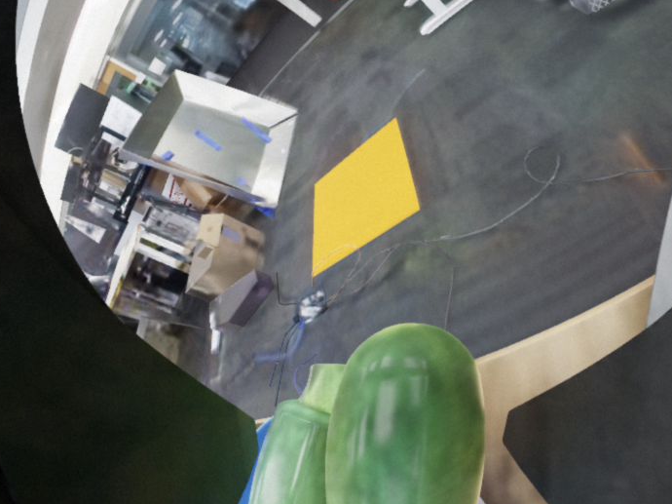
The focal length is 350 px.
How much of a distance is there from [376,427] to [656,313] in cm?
8.4

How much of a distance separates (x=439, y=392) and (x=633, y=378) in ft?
0.13

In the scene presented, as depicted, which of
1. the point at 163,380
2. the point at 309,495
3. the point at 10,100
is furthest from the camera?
the point at 309,495

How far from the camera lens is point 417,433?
0.210 feet

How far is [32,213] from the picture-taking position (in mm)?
24

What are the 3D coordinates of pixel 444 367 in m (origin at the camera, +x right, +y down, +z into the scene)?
(0.023, 0.024, 0.069)

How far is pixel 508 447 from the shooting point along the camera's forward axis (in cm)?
8.3

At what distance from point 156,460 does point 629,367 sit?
0.08 m

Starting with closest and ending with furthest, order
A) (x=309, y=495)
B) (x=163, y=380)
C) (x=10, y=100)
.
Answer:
(x=10, y=100) → (x=163, y=380) → (x=309, y=495)

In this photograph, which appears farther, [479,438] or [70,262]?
[479,438]

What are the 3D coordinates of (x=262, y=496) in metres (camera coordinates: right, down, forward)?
(-0.026, 0.085, 0.101)

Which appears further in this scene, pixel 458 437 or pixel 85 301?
pixel 458 437

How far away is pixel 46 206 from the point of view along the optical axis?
2.5cm

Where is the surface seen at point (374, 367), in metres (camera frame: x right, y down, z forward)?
(0.008, 0.025, 0.073)

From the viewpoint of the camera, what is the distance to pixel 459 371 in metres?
0.07

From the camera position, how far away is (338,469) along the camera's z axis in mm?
71

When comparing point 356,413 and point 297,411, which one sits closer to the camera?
point 356,413

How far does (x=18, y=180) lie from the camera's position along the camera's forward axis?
22 millimetres

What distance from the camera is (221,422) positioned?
0.06 meters

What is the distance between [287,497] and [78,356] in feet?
0.33

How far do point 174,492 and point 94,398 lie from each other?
0.082 feet

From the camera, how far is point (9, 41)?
0.02 metres
